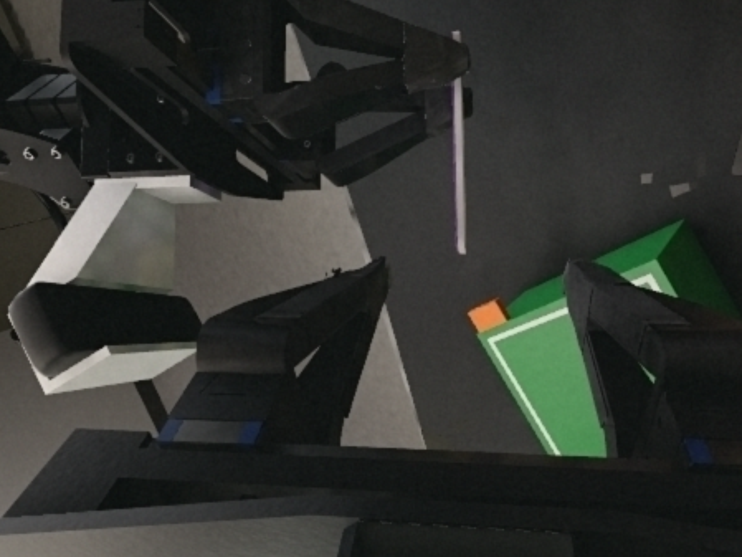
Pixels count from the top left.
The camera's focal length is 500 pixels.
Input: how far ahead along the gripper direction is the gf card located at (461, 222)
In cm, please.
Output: Estimated 2.7 cm.
